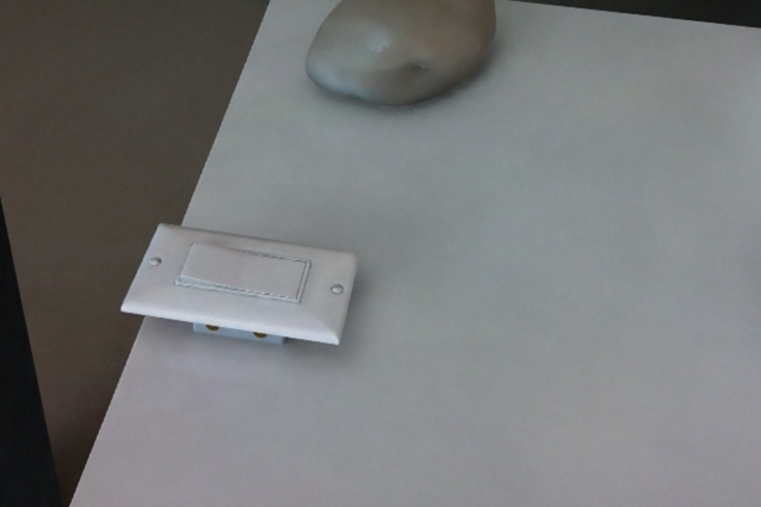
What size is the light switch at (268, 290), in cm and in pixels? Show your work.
Actual size ~ 11.4 cm
Edge pixels: (137, 271), (348, 302)
Size in pixels = sqrt((348 - 137)**2 + (302 - 271)**2) = 213 px
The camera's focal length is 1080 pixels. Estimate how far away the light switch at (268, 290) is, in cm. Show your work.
Distance = focal length * actual size / size in pixels = 1080 * 11.4 / 213 = 57.8 cm
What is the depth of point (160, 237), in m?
0.600
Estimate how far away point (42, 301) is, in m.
1.670
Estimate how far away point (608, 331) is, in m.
0.608
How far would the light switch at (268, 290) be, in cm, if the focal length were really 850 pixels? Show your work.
Distance = focal length * actual size / size in pixels = 850 * 11.4 / 213 = 45.5 cm
